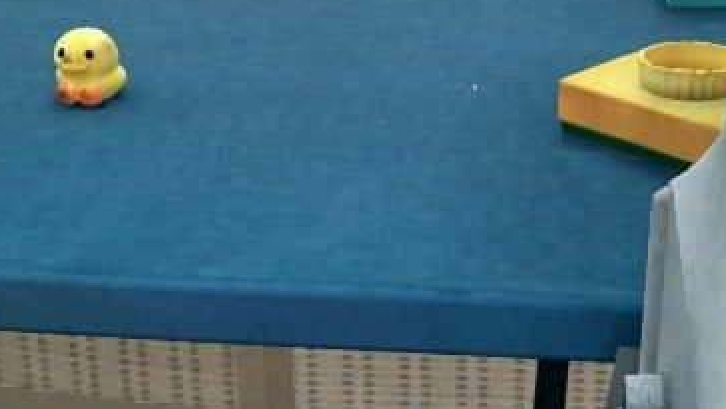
<question>How far does the camera sit from the yellow rubber duck at (x=77, y=55)?</question>
<answer>0.738 m</answer>
<question>distance camera the round yellow container at (x=674, y=77)</question>
<answer>0.652 m</answer>
<question>Of the point at (x=325, y=131) and the point at (x=556, y=251), which sits deeper in the scene?</question>
<answer>the point at (x=325, y=131)</answer>
<question>In this picture, how far from the camera is the point at (x=37, y=107)?</question>
<answer>0.749 m</answer>
<question>How much farther off is the point at (x=410, y=389) than the point at (x=634, y=193)?</question>
<answer>1.077 m</answer>
<question>Tell me if the point at (x=161, y=11) is farther away than the point at (x=374, y=259).</question>
<answer>yes</answer>
